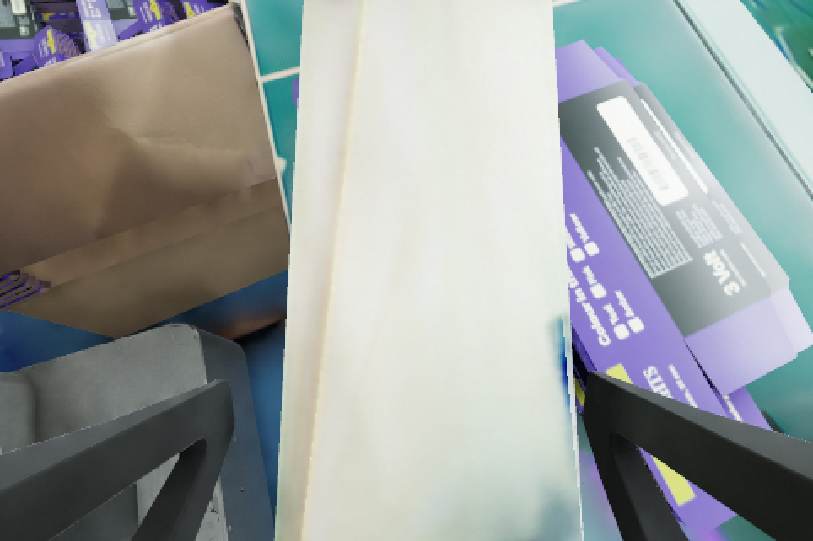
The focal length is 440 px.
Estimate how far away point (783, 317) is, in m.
0.170
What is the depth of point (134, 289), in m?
0.850
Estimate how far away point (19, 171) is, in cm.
46.6
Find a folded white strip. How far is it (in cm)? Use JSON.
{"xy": [442, 455], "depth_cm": 8.5}
